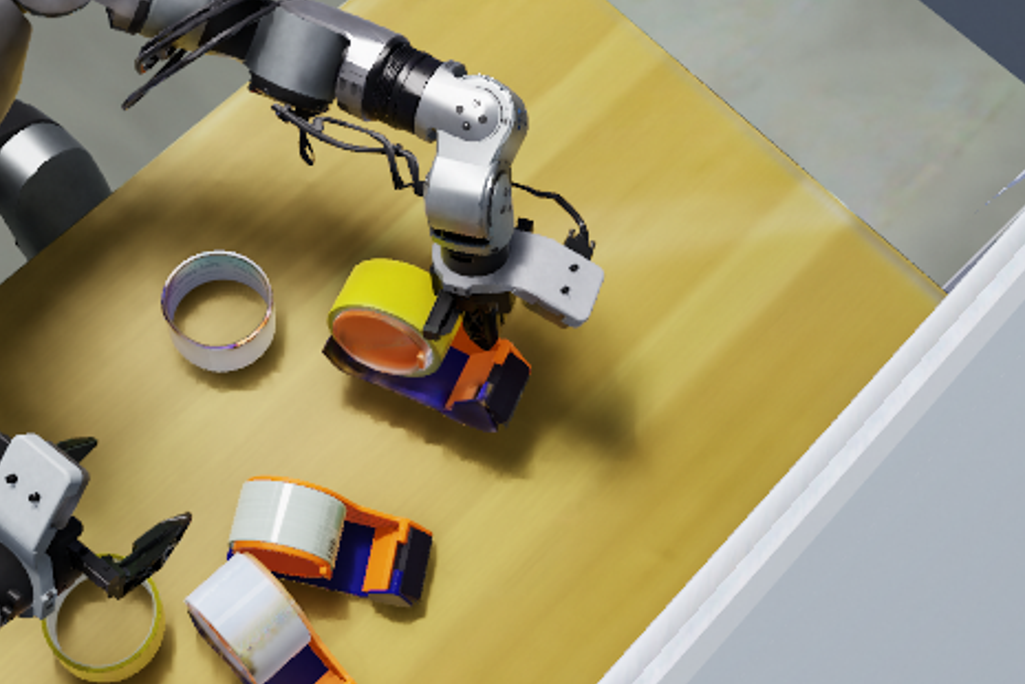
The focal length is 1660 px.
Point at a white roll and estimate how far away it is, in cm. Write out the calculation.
Location: (245, 347)
Edges: (203, 254), (237, 368)
Size in pixels = sqrt((237 - 203)**2 + (368 - 254)**2) = 119 px
Physical size ~ 9.4 cm
Depth = focal length * physical size / size in pixels = 1660 * 9.4 / 119 = 131.1 cm
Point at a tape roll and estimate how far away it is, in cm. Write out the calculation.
Location: (303, 530)
Edges: (236, 511), (341, 531)
Size in pixels = sqrt((341 - 236)**2 + (531 - 511)**2) = 107 px
Physical size ~ 7.8 cm
Depth = focal length * physical size / size in pixels = 1660 * 7.8 / 107 = 121.0 cm
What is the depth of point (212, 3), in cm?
111.7
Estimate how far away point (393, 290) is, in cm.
121.5
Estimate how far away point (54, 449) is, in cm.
98.7
